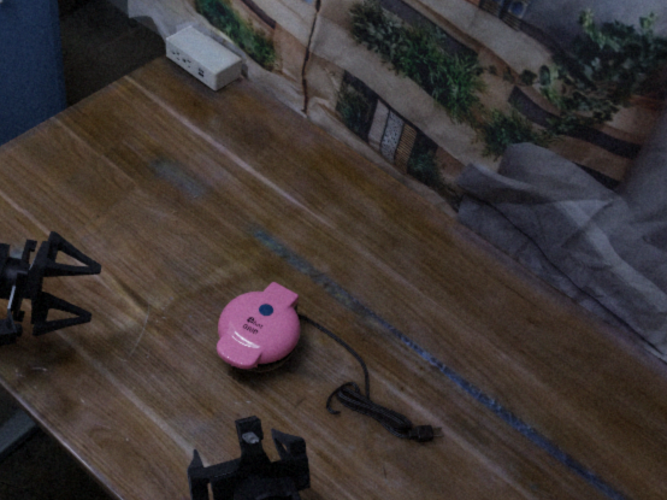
How far into the scene is the white power socket box at [201, 65], counting from the camera? No need to be exact.
Answer: Roughly 1.7m.
Who's closer to the camera, the surface at [30, 370] or the surface at [278, 109]?
Answer: The surface at [30, 370].
the pink mini sandwich press at [249, 323] or the surface at [407, 199] nearer to camera
Answer: The pink mini sandwich press at [249, 323].
Is the camera more than 5m away from the surface at [4, 458]? (Y/N)
Answer: N.
Depth to the surface at [119, 218], please. No need to be exact.
Answer: Roughly 1.5m.
Q: distance between the surface at [407, 199] and the white power socket box at [201, 65]? No need to be exact.
Answer: Roughly 0.5m.
